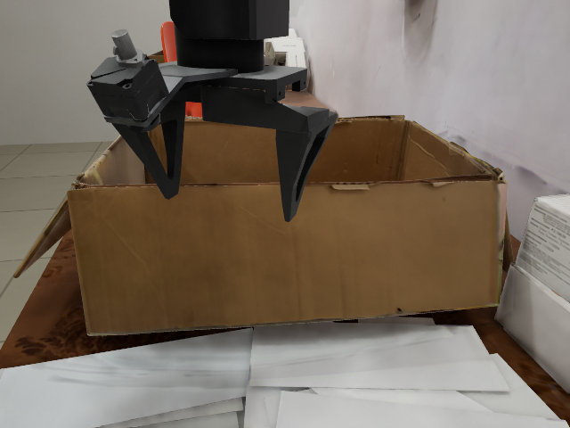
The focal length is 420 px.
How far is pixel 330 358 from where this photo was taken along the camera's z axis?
452 mm

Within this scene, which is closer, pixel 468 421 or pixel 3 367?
pixel 468 421

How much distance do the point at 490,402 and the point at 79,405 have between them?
39.8 cm

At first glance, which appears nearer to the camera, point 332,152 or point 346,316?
point 346,316

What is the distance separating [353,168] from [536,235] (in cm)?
38.7

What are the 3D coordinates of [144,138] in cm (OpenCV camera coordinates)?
(-10.0, -5.3, 29.8)

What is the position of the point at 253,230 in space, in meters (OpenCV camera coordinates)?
(-0.033, 0.017, 0.441)

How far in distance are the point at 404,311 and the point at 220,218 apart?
230 millimetres

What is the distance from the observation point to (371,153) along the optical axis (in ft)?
2.662

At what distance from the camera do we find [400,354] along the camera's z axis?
45.9 cm

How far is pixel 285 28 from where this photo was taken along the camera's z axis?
0.893 feet

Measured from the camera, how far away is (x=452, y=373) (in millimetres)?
437

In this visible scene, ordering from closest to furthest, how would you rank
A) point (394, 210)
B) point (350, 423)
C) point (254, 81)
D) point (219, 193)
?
point (254, 81) < point (350, 423) < point (219, 193) < point (394, 210)

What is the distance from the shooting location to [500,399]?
41.2 centimetres

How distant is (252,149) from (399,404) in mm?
517

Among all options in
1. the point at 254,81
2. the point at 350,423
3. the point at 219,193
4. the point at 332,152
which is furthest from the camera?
the point at 332,152

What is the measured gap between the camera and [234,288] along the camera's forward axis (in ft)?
1.457

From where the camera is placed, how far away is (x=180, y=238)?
43.5cm

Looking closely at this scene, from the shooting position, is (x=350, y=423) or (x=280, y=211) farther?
(x=280, y=211)

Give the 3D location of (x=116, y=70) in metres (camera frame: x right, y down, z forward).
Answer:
(-0.078, -0.066, 0.193)

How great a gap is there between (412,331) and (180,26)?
1.345 ft

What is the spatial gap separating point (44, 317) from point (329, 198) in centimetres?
39.8

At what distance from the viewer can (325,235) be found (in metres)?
0.451
